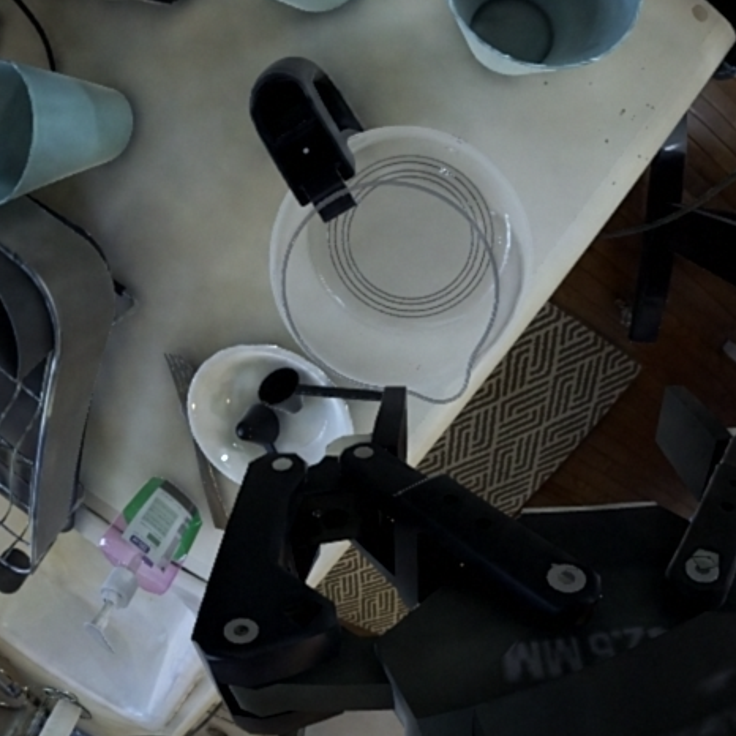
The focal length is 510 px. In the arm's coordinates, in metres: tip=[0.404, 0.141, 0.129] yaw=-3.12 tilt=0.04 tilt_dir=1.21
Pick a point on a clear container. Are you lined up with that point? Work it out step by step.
Clear container: at (392, 242)
Going straight down, the gripper lands at: (508, 320)
Gap right in the picture ≈ -0.069 m
Gap up in the picture ≈ 0.016 m
Picture right, in the arm's axes = (cos(yaw), sin(yaw)) = (cos(-3.12), sin(-3.12)) = (-1.000, -0.022)
Picture up, in the arm's axes = (-sin(yaw), cos(yaw)) = (0.022, -1.000)
Move = gap right × picture right + gap up × picture up = -0.069 × (-1.000, -0.022) + 0.016 × (0.022, -1.000) = (0.069, -0.014) m
Goal = tip + move = (0.404, 0.141) + (0.069, -0.014) = (0.473, 0.127) m
Length of the move = √(0.069² + (-0.014)²) = 0.070 m
Lined up (within 0.02 m)? 0.070 ≥ 0.02, so no
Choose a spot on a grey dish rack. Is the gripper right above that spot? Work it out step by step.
Grey dish rack: at (78, 289)
Going straight down, the gripper lands at: (508, 320)
Gap right in the picture ≈ -0.267 m
Gap up in the picture ≈ 0.012 m
Picture right, in the arm's axes = (cos(yaw), sin(yaw)) = (cos(-3.12), sin(-3.12)) = (-1.000, -0.022)
Picture up, in the arm's axes = (-sin(yaw), cos(yaw)) = (0.022, -1.000)
Move = gap right × picture right + gap up × picture up = -0.267 × (-1.000, -0.022) + 0.012 × (0.022, -1.000) = (0.267, -0.006) m
Goal = tip + move = (0.404, 0.141) + (0.267, -0.006) = (0.671, 0.135) m
Length of the move = √(0.267² + (-0.006)²) = 0.267 m
Lined up (within 0.02 m)? 0.267 ≥ 0.02, so no
